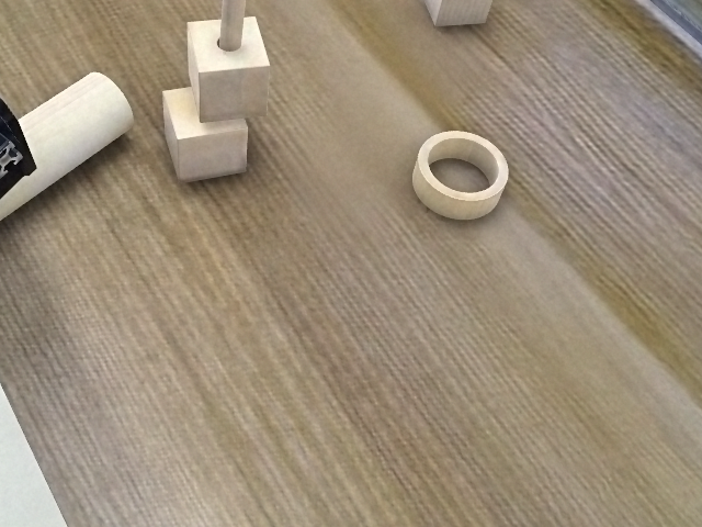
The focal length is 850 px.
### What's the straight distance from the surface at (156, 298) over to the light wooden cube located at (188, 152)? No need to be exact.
7 centimetres

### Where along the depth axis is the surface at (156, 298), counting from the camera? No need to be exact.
34 centimetres

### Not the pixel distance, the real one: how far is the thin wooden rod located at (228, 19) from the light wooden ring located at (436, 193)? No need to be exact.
12 centimetres

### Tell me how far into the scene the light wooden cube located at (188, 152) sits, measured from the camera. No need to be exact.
36 centimetres

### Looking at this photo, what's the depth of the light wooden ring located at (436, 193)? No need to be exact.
38 centimetres

